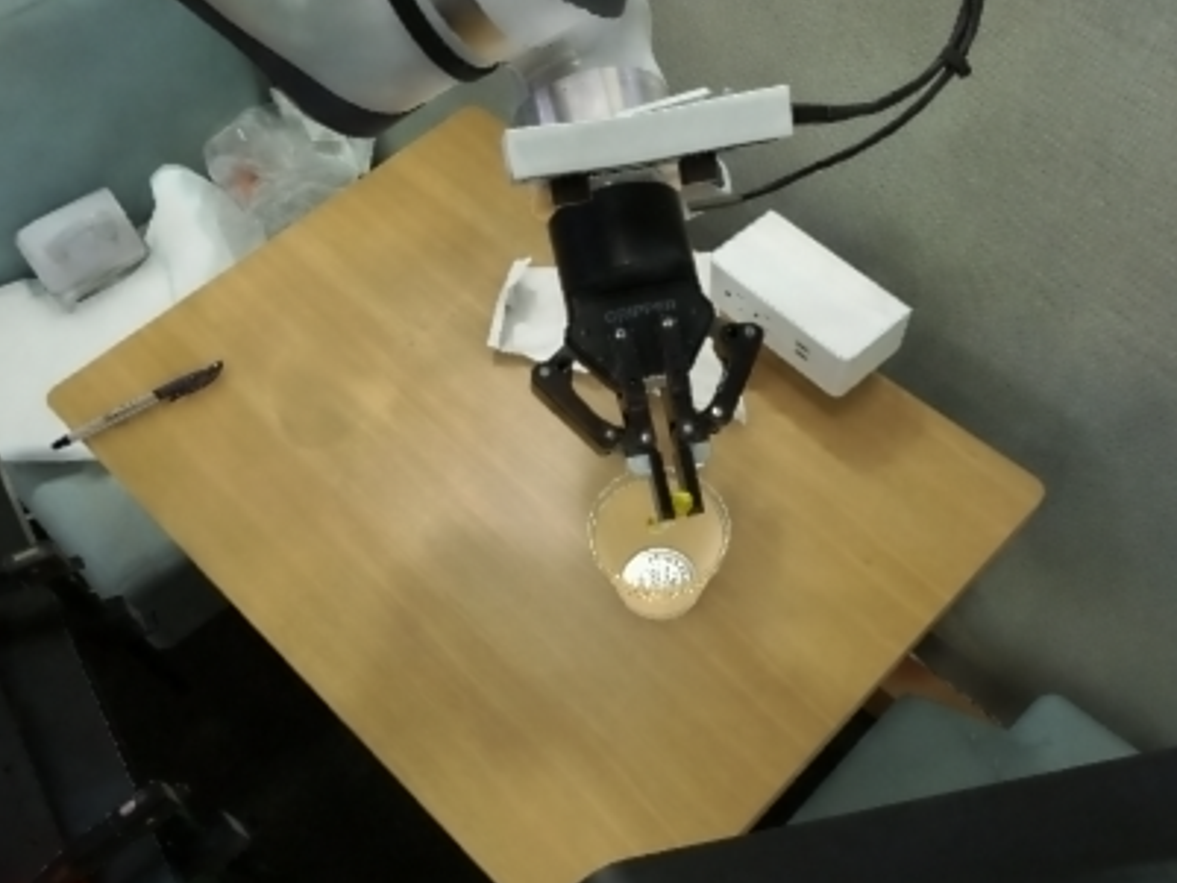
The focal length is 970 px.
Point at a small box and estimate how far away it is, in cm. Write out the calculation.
Location: (63, 256)
Endpoints: (38, 277), (126, 219)
Size in the image = sqrt((126 - 38)^2 + (277 - 219)^2) = 105 px
Actual size: about 12.3 cm
Distance = focal length * actual size / size in the image = 970 * 12.3 / 105 = 113.6 cm
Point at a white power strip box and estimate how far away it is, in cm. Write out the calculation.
Location: (837, 353)
Endpoints: (728, 241), (883, 362)
Size in the image = sqrt((883 - 728)^2 + (362 - 241)^2) = 197 px
Actual size: about 14.8 cm
Distance = focal length * actual size / size in the image = 970 * 14.8 / 197 = 72.9 cm
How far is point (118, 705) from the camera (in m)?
1.457
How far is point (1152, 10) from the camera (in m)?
0.547
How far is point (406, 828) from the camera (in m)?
1.364
